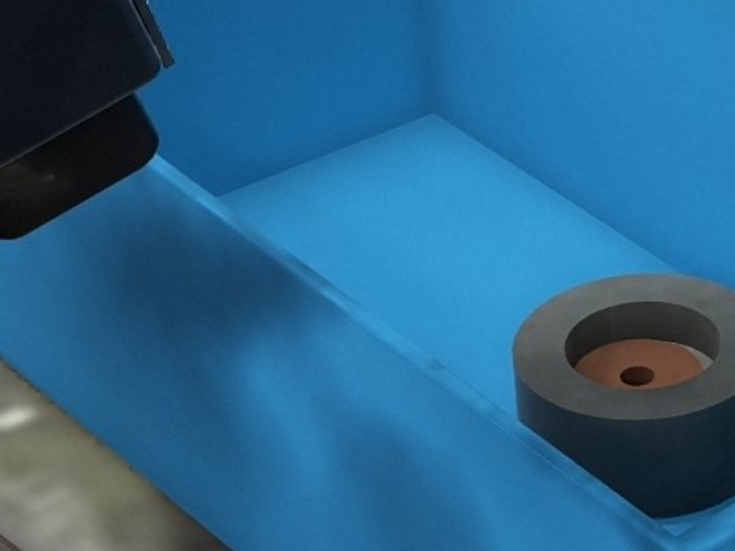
Is point (218, 145) located more distant from the camera compared to point (306, 355)?
yes

Less than 130 cm from the camera: is that where point (32, 273) is?
yes

what is distance between point (394, 246) and point (590, 425)
approximately 7.4 cm

